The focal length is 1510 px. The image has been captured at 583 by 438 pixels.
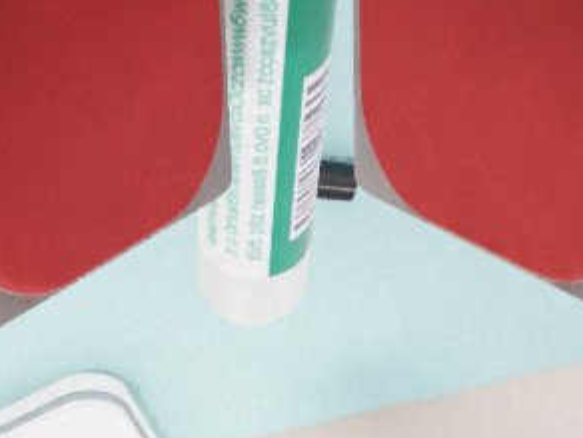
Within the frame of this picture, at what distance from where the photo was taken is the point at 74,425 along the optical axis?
480 mm

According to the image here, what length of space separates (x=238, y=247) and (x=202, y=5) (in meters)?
0.057

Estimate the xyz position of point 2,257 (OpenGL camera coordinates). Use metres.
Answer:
(-0.020, -0.003, -0.104)

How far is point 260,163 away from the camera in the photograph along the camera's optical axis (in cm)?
16.0

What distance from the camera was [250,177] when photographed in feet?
0.530

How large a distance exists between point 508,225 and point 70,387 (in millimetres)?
378

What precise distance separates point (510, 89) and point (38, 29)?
0.033 metres

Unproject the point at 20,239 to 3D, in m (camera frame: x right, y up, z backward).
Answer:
(-0.019, -0.001, -0.105)

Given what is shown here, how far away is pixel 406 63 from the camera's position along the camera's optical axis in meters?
0.118

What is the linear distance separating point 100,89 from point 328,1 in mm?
40

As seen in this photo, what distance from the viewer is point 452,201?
0.117 metres

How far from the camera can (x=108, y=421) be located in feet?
1.573

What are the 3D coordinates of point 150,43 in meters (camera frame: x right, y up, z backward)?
(-0.011, 0.013, -0.114)

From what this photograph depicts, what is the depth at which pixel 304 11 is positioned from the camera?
142 millimetres

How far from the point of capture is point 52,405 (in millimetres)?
475

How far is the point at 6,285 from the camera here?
10.5 cm

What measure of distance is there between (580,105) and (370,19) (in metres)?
0.024
